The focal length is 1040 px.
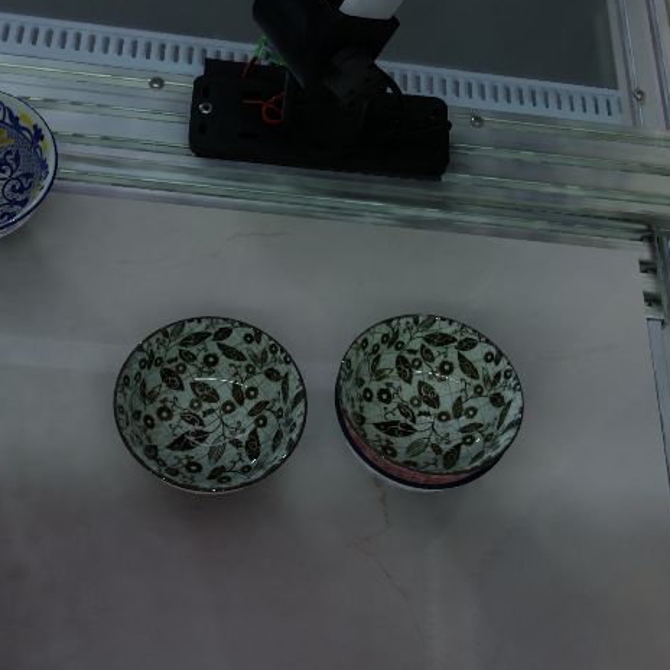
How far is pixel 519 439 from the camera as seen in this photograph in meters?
0.72

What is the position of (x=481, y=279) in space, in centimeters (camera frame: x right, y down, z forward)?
(11.0, -4.2, 78.3)

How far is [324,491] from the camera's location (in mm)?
686

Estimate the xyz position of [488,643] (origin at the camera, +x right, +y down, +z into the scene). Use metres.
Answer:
(0.097, 0.195, 0.654)

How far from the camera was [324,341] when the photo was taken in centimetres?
73.9

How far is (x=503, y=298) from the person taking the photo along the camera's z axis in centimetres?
77.8

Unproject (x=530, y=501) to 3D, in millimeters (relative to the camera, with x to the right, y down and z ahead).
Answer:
(133, 113, 704)

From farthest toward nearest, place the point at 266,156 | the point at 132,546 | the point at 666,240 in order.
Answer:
the point at 666,240 → the point at 266,156 → the point at 132,546

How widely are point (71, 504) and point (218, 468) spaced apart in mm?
95

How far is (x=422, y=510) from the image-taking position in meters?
0.69

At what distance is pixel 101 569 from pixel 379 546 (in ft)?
0.57

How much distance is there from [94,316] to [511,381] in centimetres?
28.8

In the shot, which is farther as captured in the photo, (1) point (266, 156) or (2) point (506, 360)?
(1) point (266, 156)

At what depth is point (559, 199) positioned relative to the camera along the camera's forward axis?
824 mm

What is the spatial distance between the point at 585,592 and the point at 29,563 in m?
0.35

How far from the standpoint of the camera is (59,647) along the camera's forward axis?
0.62m

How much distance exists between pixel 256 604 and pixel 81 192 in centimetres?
33.1

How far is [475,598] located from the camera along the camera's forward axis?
0.67 meters

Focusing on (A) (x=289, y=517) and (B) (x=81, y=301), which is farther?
(B) (x=81, y=301)

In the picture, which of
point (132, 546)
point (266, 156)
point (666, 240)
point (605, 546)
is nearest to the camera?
point (132, 546)

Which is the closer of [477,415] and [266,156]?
[477,415]

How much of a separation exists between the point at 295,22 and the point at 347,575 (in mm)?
357

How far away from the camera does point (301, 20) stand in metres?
0.67
